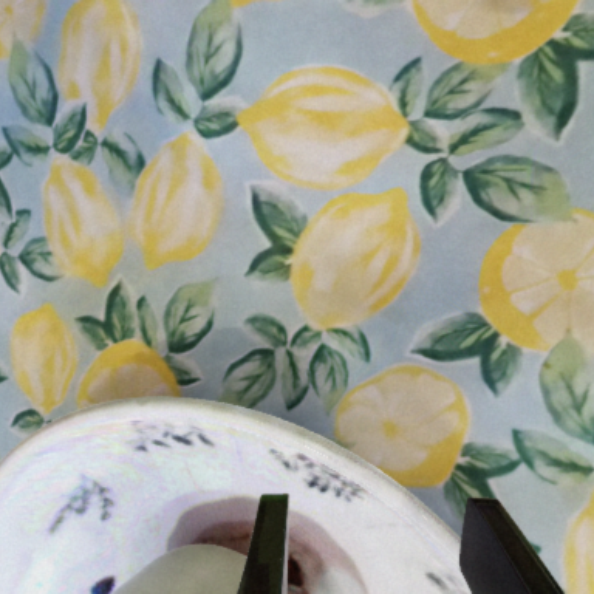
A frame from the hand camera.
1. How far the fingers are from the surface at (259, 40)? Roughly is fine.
24 cm.
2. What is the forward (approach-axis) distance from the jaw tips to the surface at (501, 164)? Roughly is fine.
10 cm.
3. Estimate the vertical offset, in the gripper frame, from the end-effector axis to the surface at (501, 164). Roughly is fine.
Up: 11 cm.
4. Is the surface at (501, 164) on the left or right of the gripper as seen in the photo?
Right.
